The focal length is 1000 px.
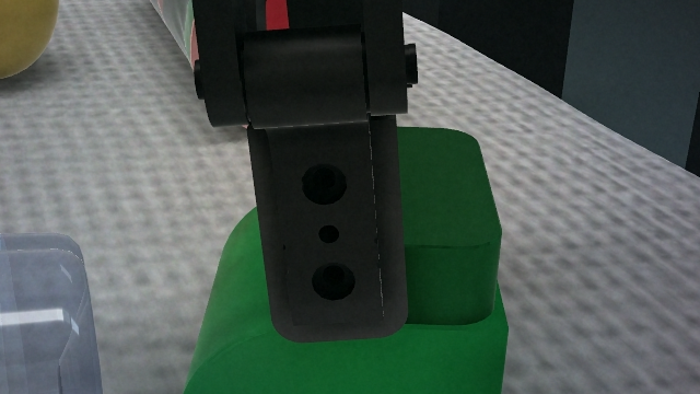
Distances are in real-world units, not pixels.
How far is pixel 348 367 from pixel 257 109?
79mm

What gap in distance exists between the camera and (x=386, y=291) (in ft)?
0.518

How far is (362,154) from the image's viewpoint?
0.140m

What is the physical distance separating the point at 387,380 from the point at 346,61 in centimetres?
8.6

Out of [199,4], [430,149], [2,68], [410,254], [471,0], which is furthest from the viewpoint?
[471,0]

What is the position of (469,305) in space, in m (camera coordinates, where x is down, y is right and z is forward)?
(0.020, 0.022, 0.182)

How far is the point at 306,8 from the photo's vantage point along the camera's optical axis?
0.232m

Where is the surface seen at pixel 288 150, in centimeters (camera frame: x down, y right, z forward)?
(-0.7, -0.9, 14.0)

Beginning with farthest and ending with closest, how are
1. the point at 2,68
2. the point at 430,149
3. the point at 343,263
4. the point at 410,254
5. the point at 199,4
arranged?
the point at 2,68, the point at 430,149, the point at 410,254, the point at 343,263, the point at 199,4

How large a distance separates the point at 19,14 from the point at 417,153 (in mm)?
242

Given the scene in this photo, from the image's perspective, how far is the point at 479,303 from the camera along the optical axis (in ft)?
0.599

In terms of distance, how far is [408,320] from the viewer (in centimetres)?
18.3

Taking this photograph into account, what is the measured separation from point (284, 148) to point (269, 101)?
22 millimetres

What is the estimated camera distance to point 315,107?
119 millimetres

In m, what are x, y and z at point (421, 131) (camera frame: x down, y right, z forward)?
(-0.015, 0.016, 0.226)

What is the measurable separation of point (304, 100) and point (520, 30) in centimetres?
84.8

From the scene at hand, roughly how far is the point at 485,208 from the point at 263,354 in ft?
0.165

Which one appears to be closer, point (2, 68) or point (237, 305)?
point (237, 305)

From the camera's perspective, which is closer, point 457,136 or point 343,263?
point 343,263

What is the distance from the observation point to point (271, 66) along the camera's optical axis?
11.7cm

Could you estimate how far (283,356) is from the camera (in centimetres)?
18.4

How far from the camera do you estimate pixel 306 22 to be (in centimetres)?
23.3

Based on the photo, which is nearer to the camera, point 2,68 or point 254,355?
point 254,355
